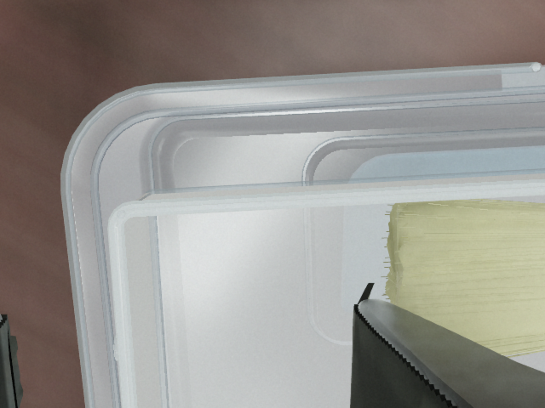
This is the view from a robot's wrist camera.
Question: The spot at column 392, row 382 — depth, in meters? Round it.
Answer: 0.06 meters.

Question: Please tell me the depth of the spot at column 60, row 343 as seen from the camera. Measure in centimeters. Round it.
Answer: 23 centimeters.

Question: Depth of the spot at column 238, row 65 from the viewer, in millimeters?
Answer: 214 millimeters.

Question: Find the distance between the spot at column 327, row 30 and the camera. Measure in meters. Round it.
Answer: 0.21 meters.

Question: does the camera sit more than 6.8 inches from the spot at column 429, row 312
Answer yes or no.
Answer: No.

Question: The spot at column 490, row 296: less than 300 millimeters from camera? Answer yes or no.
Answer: Yes.

